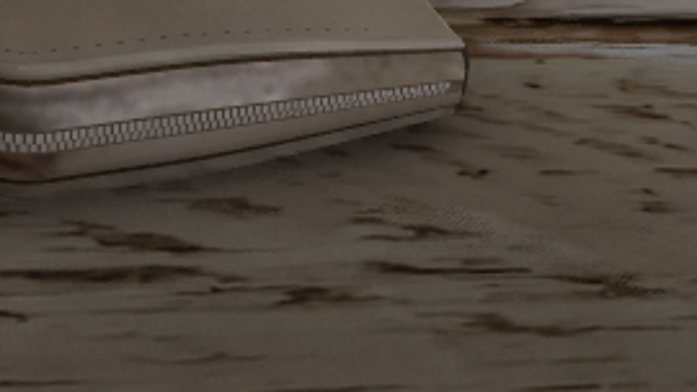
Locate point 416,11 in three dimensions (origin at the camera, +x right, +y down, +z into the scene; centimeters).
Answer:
(1.2, -3.3, 35.1)

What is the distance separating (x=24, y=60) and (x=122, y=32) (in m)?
0.018

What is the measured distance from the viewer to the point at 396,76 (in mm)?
340

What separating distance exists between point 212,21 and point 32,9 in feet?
0.097

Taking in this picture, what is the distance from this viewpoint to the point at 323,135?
0.344m

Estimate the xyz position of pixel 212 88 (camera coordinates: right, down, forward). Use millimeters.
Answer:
(-22, -18, 326)

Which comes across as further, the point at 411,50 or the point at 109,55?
the point at 411,50

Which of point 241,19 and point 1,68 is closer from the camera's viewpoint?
point 1,68

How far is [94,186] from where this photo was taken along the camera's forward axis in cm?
33.0

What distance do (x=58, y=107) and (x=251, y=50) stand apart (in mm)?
33

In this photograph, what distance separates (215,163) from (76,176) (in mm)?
24

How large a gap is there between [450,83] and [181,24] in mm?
49

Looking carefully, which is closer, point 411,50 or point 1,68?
point 1,68

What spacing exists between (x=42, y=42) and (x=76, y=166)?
0.021m

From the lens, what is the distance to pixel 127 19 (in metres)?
0.329

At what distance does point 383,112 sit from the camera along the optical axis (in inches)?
13.50

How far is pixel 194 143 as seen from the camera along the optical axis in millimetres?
331

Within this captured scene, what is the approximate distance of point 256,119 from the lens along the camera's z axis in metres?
0.333

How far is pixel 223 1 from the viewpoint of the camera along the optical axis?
0.338 m

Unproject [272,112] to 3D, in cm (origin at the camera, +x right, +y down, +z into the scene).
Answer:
(-1.3, -1.4, 33.3)

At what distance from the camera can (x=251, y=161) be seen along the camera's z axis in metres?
0.340
